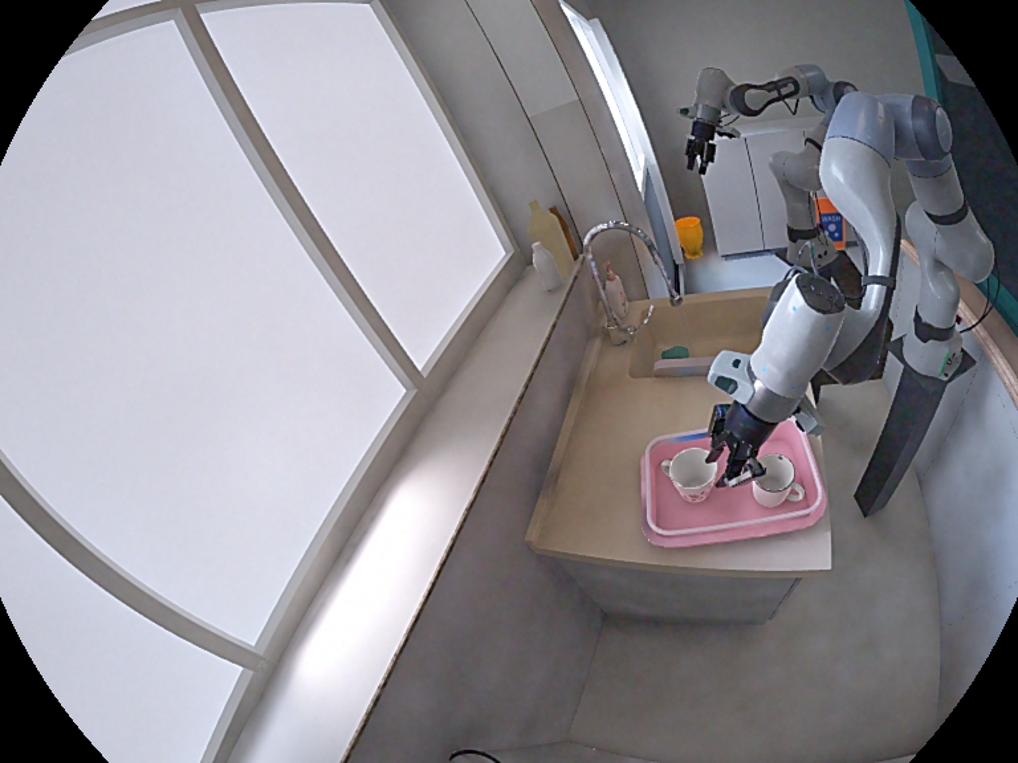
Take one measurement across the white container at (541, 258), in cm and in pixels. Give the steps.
Physical span ≈ 15.0 cm
Edges: (535, 242), (555, 288)
Span in pixels = sqrt((555 - 535)^2 + (288 - 242)^2) = 50 px
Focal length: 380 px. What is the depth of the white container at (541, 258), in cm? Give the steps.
Depth = focal length * physical span / span in pixels = 380 * 15.0 / 50 = 114.0 cm
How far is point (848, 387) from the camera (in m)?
1.314
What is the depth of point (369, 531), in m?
0.652
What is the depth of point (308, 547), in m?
0.610
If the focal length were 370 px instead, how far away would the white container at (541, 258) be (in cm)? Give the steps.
Depth = focal length * physical span / span in pixels = 370 * 15.0 / 50 = 111.0 cm
